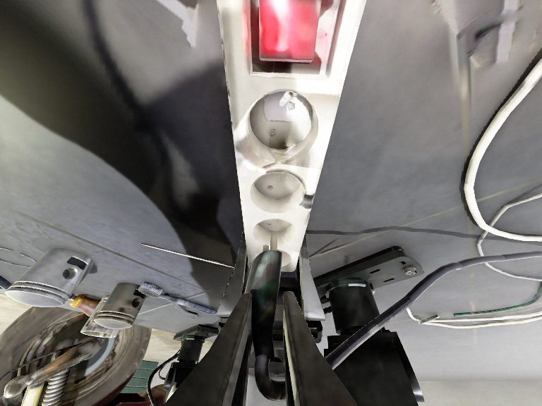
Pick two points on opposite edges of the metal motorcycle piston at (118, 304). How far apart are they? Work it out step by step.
Physical span ≈ 5.9 cm
Opposite edges: (108, 298), (137, 315)
Span in pixels = √((137 − 108)² + (315 − 298)²) = 34 px
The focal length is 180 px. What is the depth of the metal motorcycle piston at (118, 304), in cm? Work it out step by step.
Depth = focal length × physical span / span in pixels = 180 × 5.9 / 34 = 31.2 cm
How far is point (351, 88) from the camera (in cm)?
11.6
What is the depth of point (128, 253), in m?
0.27
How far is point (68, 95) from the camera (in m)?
0.12
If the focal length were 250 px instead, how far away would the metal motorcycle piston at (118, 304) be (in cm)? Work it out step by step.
Depth = focal length × physical span / span in pixels = 250 × 5.9 / 34 = 43.4 cm
